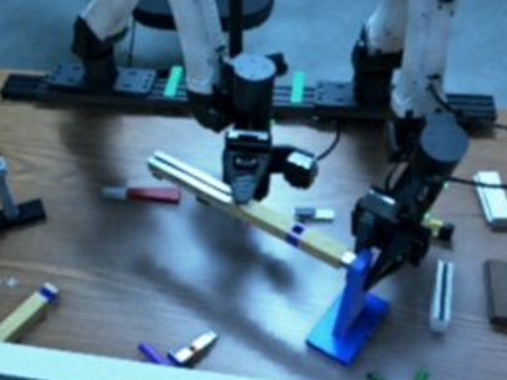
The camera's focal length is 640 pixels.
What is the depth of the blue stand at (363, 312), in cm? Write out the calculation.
True span ≈ 6.6 cm
Endpoints: (336, 296), (378, 322)
Span in pixels = √((378 − 336)² + (322 − 296)²) = 49 px
Distance = focal length × true span ÷ span in pixels = 640 × 6.6 ÷ 49 = 86.2 cm
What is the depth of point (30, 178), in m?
1.09
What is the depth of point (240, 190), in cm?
84.8
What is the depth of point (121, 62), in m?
2.60
